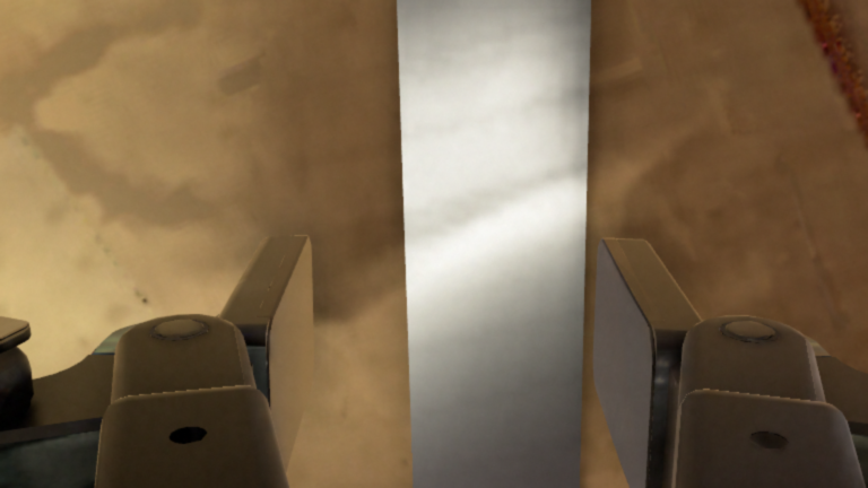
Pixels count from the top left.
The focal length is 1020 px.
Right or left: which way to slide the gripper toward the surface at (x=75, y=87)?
left

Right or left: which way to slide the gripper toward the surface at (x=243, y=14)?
left

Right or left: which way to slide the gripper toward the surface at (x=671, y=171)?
right

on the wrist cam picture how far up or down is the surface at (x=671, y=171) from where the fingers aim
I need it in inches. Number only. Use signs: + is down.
-0.7

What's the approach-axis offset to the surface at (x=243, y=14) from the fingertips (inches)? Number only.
0.3

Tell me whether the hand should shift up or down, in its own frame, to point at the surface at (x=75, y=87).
up

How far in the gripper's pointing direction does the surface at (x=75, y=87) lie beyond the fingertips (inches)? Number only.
0.3

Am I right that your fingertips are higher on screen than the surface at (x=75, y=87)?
no

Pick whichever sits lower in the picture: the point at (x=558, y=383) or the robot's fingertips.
the point at (x=558, y=383)

